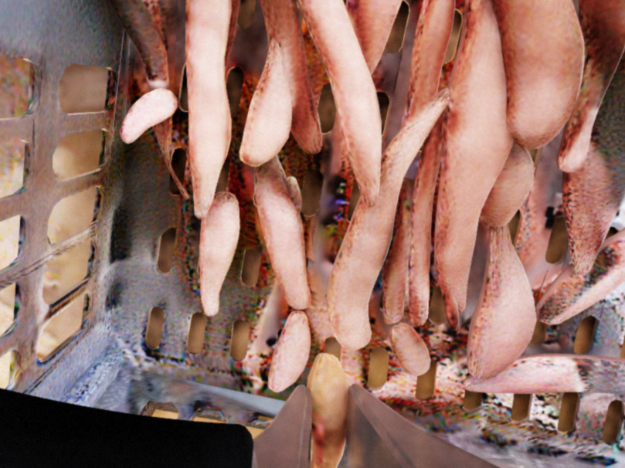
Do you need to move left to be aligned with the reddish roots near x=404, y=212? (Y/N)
N
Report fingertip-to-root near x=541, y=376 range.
about 17.2 cm
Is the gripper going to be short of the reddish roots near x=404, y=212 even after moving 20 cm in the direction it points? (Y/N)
N
